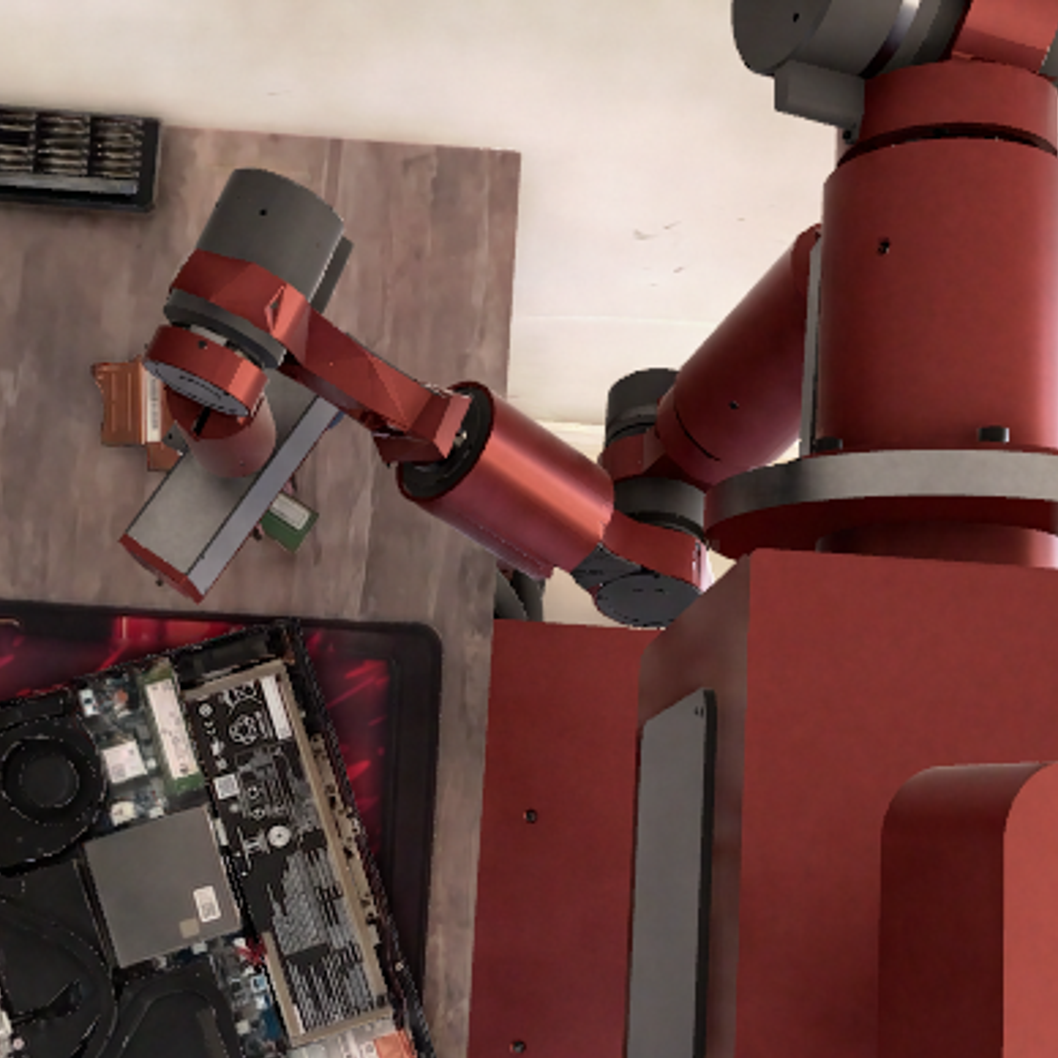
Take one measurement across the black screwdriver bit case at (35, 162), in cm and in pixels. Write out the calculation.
Physical size ≈ 6.6 cm
Edge pixels: (32, 204), (40, 109)
Apparent size = √((40 - 32)² + (204 - 109)²) = 95 px
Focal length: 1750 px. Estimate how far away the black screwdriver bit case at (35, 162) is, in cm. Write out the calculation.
Depth = focal length · physical size / apparent size = 1750 · 6.6 / 95 = 121.6 cm
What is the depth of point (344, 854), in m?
1.090
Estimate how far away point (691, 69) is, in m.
1.058
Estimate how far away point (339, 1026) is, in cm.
105.6
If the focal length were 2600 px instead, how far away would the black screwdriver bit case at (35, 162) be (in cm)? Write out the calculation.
Depth = focal length · physical size / apparent size = 2600 · 6.6 / 95 = 180.6 cm
